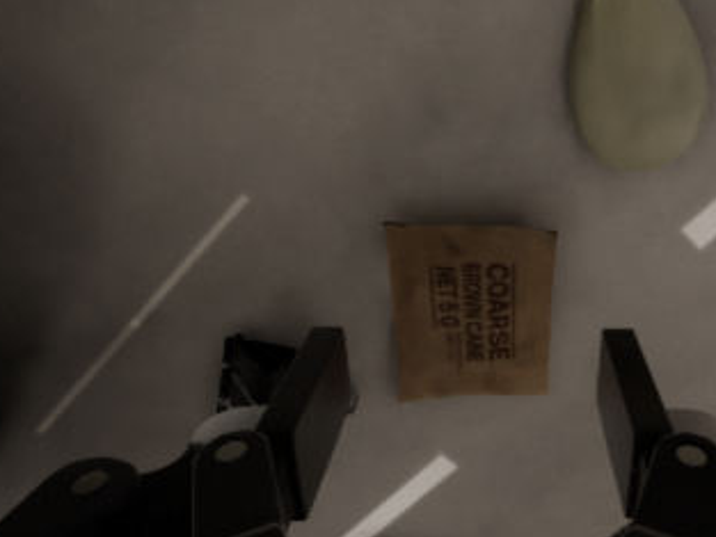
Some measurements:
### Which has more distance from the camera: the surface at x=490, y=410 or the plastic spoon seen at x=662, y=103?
The surface at x=490, y=410

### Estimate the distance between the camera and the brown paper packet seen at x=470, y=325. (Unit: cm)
17.5cm

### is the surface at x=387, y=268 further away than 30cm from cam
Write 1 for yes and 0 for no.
0

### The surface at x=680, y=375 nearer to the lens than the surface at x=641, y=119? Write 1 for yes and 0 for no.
0

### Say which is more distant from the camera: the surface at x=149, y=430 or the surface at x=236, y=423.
The surface at x=149, y=430

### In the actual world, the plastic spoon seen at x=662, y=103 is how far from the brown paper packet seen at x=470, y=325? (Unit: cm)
8.2cm

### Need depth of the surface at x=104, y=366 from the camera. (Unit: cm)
21.2cm

